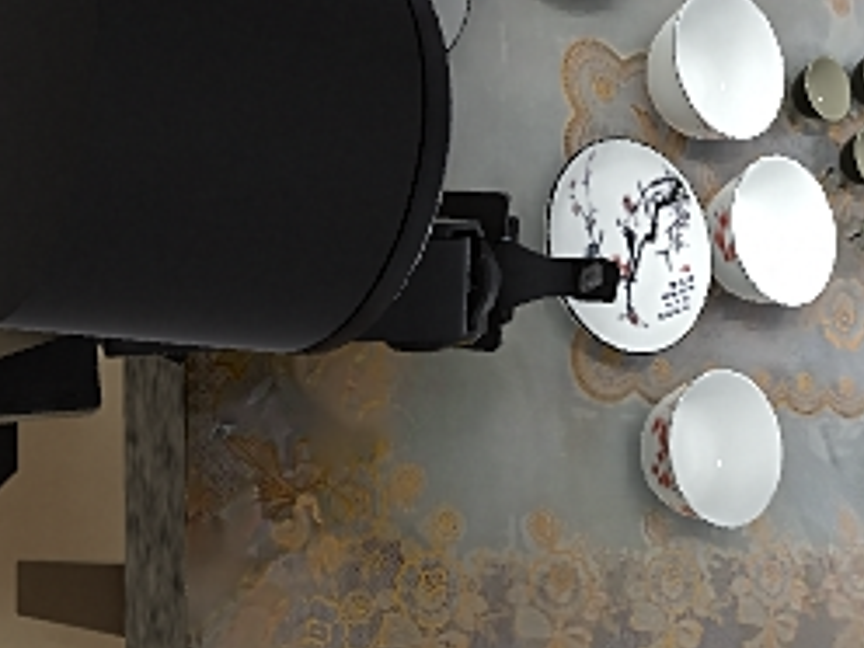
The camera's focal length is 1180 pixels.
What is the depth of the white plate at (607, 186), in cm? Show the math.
Physical span ≈ 18.1 cm
Edges: (627, 140), (627, 355)
Apparent span = 355 - 140 = 215 px
Distance from the camera = focal length · physical span / apparent span = 1180 · 18.1 / 215 = 99.3 cm
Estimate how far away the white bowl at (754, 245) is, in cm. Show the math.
Physical span ≈ 12.8 cm
Edges: (769, 156), (769, 302)
Apparent span = 302 - 156 = 146 px
Distance from the camera = focal length · physical span / apparent span = 1180 · 12.8 / 146 = 103.5 cm
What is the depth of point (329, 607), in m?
0.86
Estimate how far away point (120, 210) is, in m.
0.27
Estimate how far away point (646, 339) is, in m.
1.00
